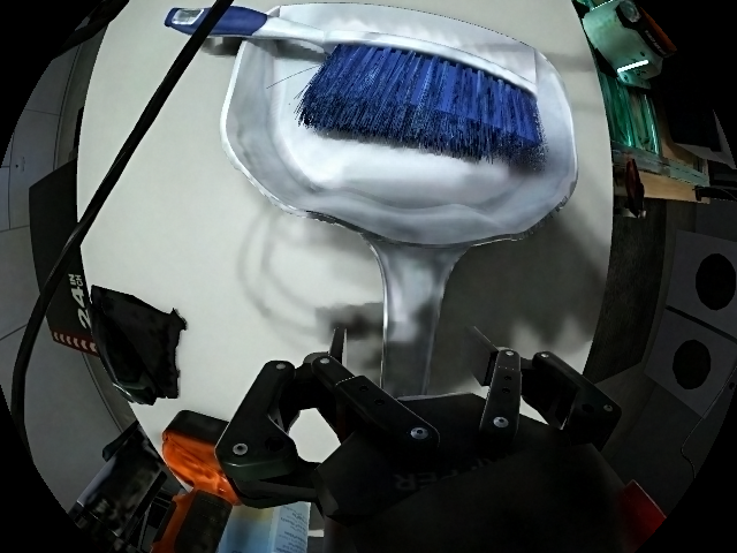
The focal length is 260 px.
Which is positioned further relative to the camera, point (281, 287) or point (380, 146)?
point (281, 287)

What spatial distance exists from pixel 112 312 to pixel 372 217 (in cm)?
29.1

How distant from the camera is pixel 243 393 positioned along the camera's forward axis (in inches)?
8.66

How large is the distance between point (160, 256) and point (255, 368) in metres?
0.133

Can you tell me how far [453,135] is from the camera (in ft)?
0.506

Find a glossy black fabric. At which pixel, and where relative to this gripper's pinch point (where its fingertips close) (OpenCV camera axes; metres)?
[130,386], offset (-0.269, 0.075, 0.012)

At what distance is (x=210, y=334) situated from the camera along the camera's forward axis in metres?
0.204

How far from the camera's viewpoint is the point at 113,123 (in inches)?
5.74

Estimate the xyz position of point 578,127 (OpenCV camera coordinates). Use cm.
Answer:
(20.7, -14.7, 17.2)

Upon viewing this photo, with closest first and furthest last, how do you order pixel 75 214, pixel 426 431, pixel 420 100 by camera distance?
pixel 426 431 < pixel 420 100 < pixel 75 214

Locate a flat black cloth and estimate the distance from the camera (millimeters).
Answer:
(134, 320), 190 millimeters

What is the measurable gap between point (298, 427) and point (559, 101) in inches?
15.00

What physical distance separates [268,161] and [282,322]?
122mm

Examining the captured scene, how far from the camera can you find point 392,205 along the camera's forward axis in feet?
0.597

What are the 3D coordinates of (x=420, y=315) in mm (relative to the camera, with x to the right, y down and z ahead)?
(30, 22, 150)

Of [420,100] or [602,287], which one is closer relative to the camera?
[420,100]

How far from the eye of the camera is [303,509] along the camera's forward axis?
0.779 feet

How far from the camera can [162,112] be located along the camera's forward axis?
152 millimetres

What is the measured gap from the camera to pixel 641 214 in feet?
0.877
